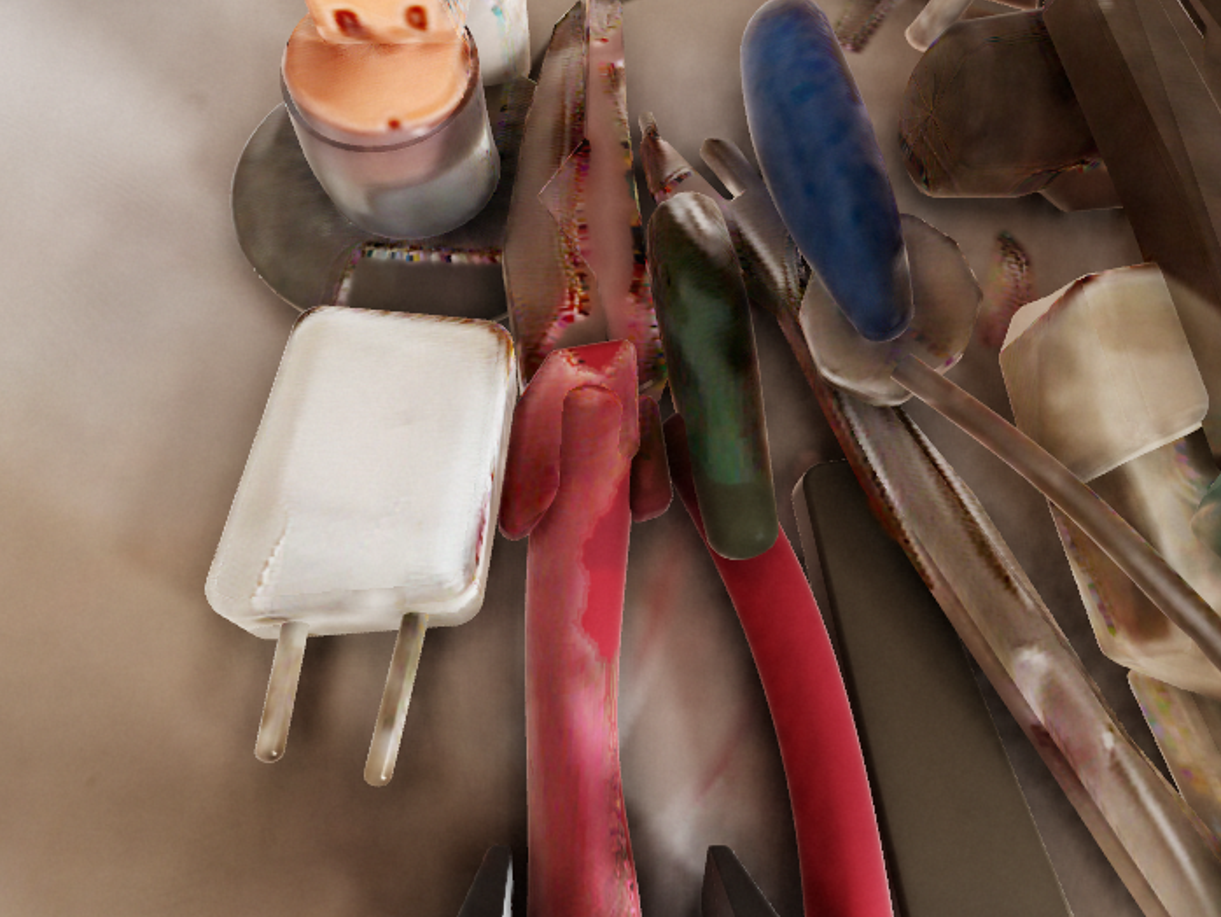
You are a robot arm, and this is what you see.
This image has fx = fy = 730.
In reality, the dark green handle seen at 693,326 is 17 mm wide.
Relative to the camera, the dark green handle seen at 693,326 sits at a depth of 136 mm.
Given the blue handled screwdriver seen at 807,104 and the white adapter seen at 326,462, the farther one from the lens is the blue handled screwdriver.
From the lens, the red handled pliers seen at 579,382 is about 132 mm away.
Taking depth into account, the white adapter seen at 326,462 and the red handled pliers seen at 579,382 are 47 mm apart.
